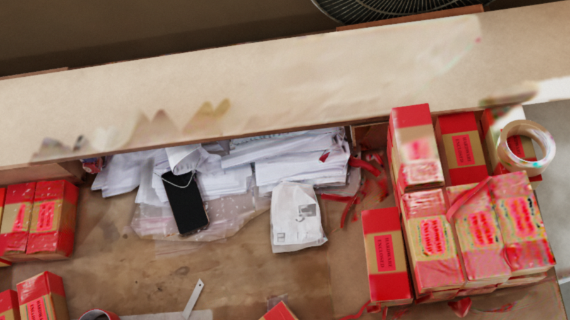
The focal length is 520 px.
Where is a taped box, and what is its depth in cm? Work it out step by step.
Position in the image: (463, 163)
Edges: (440, 152), (481, 144)
Span in pixels = √((481 - 440)² + (152 - 144)²) = 42 px
Real span ≈ 9.3 cm
Distance = focal length · real span / span in pixels = 520 · 9.3 / 42 = 115.1 cm
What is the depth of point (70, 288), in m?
1.276
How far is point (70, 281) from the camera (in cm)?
128.2
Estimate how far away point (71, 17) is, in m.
1.341
